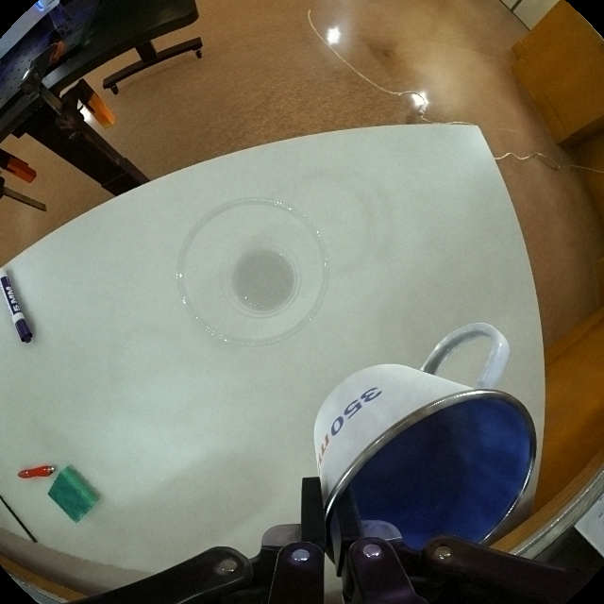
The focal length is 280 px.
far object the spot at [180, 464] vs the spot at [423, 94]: The spot at [423, 94]
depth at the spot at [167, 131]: 0.990 meters
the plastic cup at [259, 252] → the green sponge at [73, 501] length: 0.409 meters
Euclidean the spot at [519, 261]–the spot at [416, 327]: 0.171 meters
